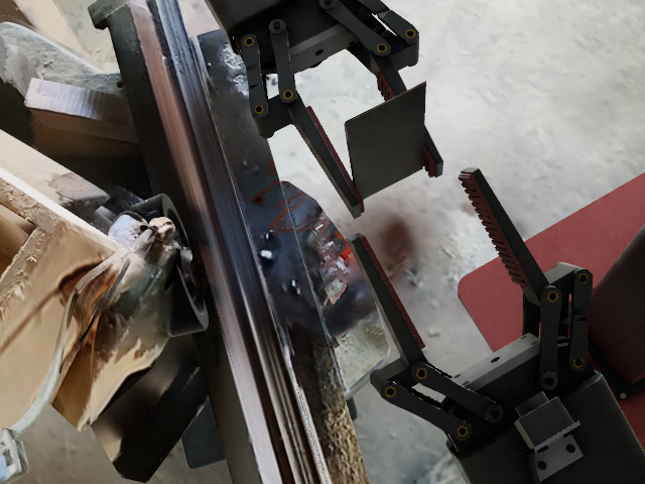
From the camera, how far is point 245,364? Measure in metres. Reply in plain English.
Approximately 0.704 m.
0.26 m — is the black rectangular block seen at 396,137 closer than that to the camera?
no
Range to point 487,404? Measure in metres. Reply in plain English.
Point 487,404 sits about 0.527 m away.
